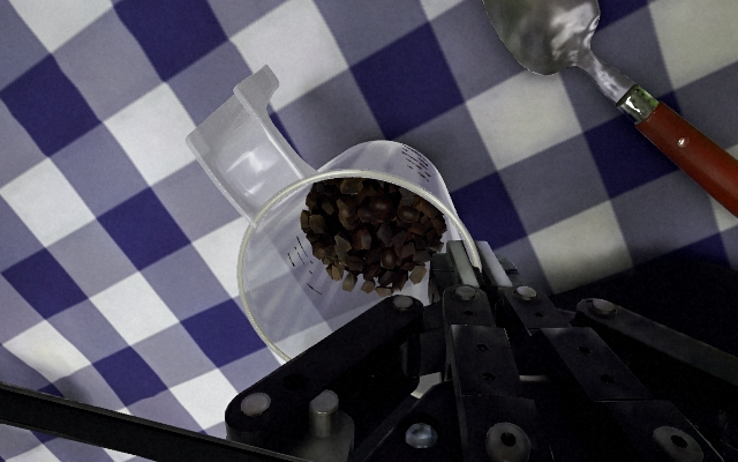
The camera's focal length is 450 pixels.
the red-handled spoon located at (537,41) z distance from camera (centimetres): 20.5
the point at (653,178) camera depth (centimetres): 22.6
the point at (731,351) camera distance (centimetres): 19.8
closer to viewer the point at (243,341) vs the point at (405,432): point at (405,432)
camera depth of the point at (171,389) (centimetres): 31.4
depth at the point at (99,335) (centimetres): 30.2
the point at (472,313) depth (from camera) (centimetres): 11.7
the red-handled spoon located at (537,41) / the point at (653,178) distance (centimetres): 9.2
